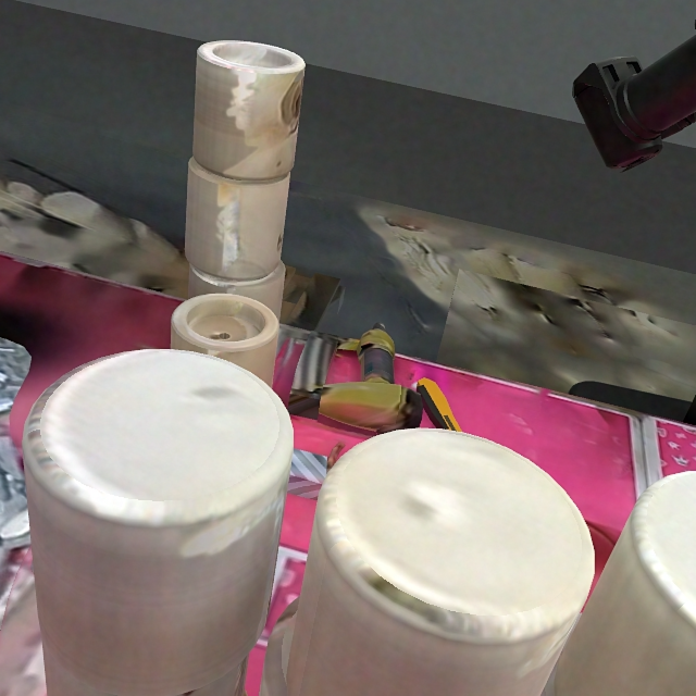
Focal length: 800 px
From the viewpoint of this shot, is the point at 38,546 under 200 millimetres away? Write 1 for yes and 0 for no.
0
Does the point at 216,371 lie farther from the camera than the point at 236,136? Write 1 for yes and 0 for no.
0
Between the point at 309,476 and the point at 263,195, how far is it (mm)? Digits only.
338
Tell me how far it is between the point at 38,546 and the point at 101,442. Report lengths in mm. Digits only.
61
